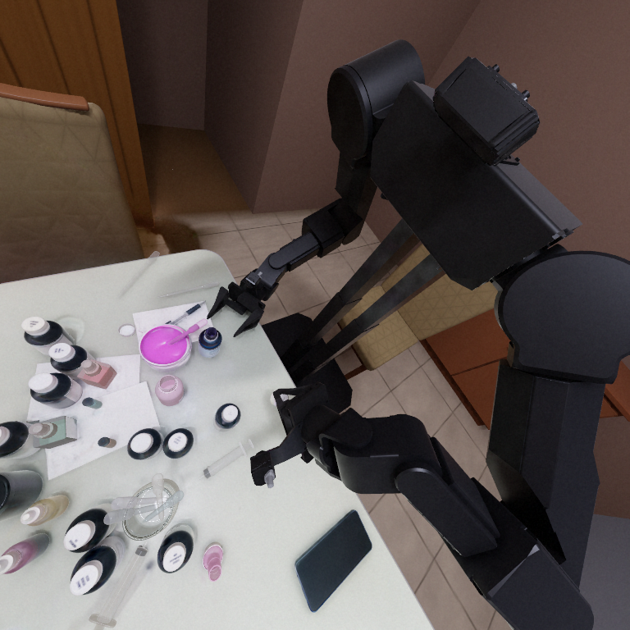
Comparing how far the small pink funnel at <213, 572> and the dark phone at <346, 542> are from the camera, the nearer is the small pink funnel.
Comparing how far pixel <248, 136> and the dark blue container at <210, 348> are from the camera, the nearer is the dark blue container at <210, 348>.
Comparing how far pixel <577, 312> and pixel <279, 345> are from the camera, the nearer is pixel <577, 312>.
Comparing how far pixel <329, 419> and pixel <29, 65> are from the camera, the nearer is pixel <329, 419>.
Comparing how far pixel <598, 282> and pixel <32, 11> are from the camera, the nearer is pixel <598, 282>.
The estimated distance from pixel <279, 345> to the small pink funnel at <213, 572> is ninety-eight centimetres.
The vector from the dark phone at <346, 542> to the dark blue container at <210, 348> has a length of fifty centimetres.
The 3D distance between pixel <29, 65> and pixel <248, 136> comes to one hundred fourteen centimetres.
